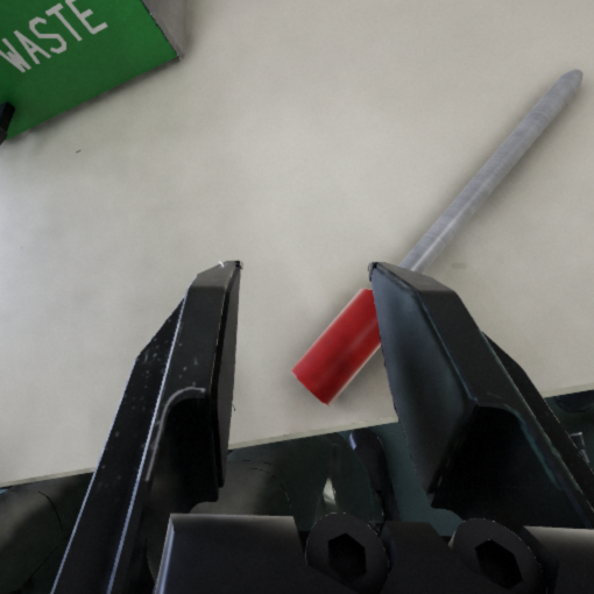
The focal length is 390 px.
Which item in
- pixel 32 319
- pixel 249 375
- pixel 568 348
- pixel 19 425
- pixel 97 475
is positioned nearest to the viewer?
pixel 97 475

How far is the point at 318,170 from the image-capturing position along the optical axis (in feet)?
0.609

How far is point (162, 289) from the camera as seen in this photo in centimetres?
19.0

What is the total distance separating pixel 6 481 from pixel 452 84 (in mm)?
275

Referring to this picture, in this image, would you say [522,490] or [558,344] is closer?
[522,490]

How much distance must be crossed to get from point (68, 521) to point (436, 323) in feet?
1.574

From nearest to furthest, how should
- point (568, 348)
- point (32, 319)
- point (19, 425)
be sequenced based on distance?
point (568, 348) < point (19, 425) < point (32, 319)

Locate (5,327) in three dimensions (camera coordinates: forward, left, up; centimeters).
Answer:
(21.7, 17.4, -1.8)

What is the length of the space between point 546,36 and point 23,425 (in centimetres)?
30.0

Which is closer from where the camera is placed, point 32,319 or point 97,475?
point 97,475

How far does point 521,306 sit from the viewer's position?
5.52 inches

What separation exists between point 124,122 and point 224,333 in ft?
0.840

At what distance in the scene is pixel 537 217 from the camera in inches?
5.84

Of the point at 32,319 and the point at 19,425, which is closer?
the point at 19,425

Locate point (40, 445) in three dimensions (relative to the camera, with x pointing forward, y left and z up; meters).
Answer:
(0.179, 0.121, -0.068)

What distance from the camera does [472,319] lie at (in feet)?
0.242

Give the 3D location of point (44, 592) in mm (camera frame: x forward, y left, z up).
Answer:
(372, 234, -268)

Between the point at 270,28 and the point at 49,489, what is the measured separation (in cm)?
47.4

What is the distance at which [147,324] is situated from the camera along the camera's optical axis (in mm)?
185

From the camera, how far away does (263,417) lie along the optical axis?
0.153m

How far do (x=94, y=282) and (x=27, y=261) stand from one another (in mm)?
69

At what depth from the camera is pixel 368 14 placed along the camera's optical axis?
0.214m

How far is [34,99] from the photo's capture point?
26.8 centimetres
